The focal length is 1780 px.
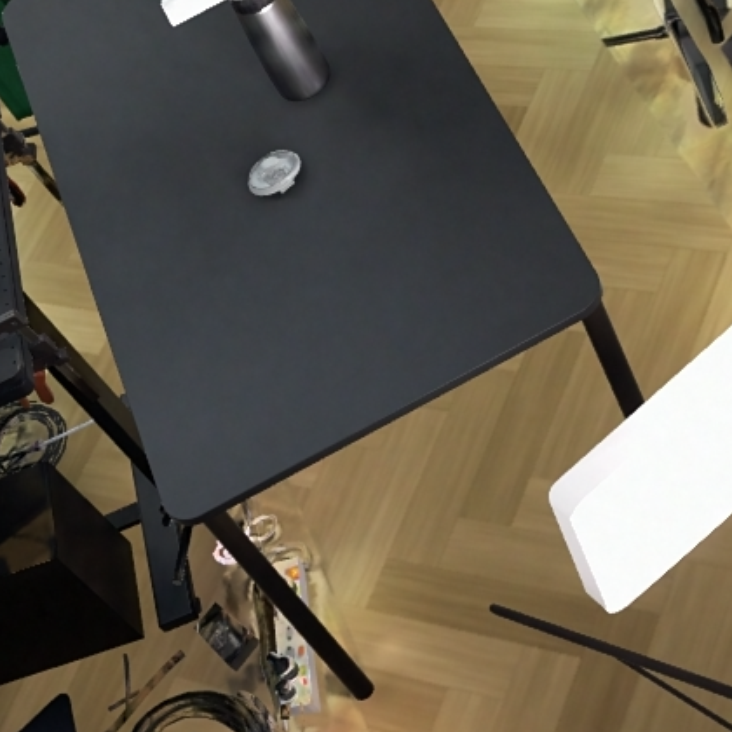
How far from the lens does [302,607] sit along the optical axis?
2.84 metres

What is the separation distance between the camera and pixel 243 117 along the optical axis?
9.458 feet

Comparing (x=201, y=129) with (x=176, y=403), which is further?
(x=201, y=129)

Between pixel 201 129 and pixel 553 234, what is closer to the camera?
pixel 553 234

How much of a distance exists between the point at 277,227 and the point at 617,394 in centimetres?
57.8

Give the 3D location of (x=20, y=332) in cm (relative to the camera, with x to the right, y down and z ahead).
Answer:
(-51.3, -5.1, 263.7)

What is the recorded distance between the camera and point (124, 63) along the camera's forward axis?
3.07 meters

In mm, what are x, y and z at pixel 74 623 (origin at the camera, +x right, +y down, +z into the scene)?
(-525, 462, 3186)

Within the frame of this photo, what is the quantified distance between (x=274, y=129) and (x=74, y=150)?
1.237 ft

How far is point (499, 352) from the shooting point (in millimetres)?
2432

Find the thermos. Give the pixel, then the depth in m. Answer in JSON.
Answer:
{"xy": [288, 39], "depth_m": 2.755}

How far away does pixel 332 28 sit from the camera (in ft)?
9.58

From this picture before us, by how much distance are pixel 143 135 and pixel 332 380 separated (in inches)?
26.53

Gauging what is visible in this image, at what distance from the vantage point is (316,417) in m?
2.49

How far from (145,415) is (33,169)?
65.5cm

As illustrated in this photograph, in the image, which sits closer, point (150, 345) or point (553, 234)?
point (553, 234)

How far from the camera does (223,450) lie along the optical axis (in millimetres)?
2515

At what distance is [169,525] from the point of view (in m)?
3.35
